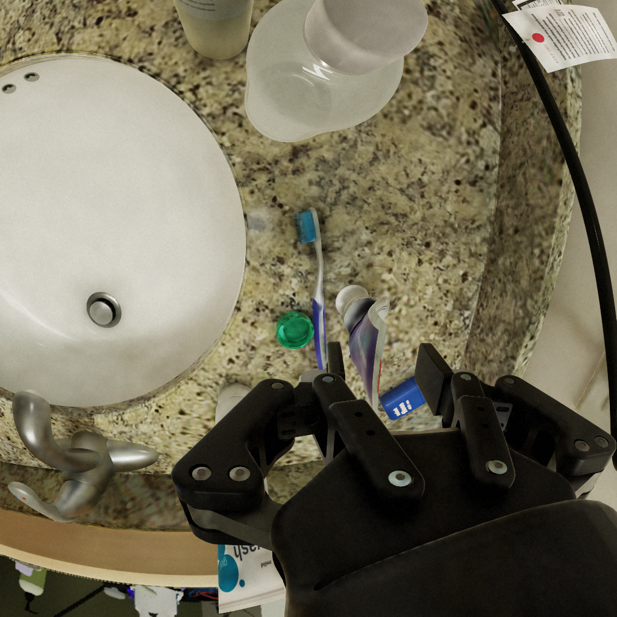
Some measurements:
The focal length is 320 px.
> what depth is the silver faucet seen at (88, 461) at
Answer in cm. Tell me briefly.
Somewhere near 24.7 cm.
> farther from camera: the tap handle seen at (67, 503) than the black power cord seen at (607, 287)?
yes
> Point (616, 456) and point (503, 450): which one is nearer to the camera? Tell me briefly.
I'd say point (503, 450).
